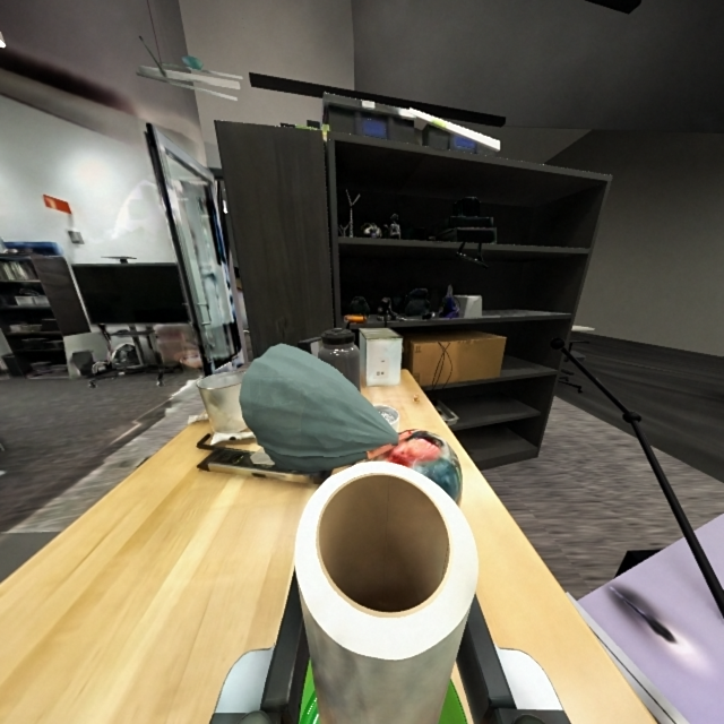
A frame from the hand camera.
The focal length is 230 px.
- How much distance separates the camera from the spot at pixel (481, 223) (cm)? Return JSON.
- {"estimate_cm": 121.5}
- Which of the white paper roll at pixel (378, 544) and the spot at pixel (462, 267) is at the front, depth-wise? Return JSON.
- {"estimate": "white paper roll at pixel (378, 544)"}
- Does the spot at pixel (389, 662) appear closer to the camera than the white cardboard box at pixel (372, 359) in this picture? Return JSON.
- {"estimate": true}
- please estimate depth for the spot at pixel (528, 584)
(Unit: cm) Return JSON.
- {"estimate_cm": 23.8}
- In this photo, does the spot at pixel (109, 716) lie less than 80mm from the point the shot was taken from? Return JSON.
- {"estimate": false}
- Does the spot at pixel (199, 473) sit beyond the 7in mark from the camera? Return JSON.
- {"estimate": true}
